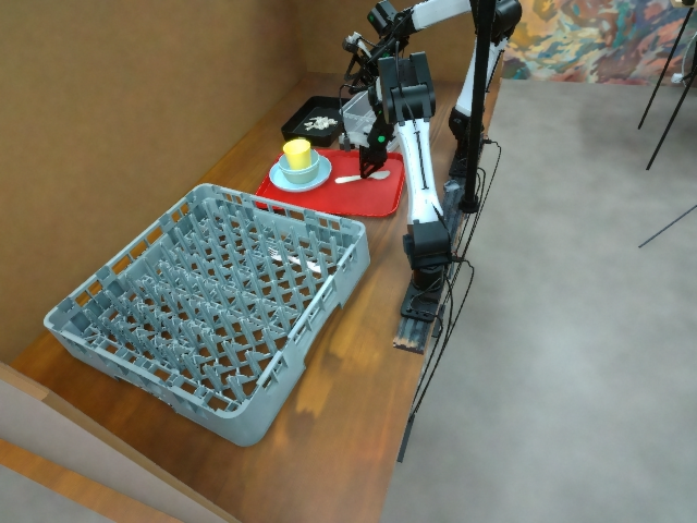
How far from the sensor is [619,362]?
156.5 cm

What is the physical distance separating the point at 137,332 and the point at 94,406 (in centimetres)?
15.4

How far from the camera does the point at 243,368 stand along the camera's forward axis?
819mm

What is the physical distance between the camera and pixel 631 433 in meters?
1.388

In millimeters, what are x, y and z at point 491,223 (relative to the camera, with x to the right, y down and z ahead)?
(739, -194, 2154)

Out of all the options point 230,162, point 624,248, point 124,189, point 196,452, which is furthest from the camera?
point 624,248

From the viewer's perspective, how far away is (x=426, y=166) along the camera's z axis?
31.16 inches

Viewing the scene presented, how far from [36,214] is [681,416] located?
1956 millimetres

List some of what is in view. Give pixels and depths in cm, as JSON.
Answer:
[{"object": "gray dishwasher rack", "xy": [73, 321], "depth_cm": 88.8}, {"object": "light green bowl", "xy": [309, 178], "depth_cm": 120.0}, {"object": "light blue plate", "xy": [278, 175], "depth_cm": 126.2}]

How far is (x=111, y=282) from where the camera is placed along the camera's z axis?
0.945 m

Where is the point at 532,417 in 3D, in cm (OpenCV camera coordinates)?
(63.9, 54.4, 145.3)

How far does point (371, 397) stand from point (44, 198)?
790 millimetres

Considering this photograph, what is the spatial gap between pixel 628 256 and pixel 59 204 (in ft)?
7.115

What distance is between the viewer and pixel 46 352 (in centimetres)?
89.3

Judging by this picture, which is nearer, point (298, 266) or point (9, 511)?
point (298, 266)

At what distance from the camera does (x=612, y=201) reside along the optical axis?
2.188 meters

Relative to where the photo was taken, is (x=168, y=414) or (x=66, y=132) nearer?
(x=168, y=414)

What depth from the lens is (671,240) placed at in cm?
196.0
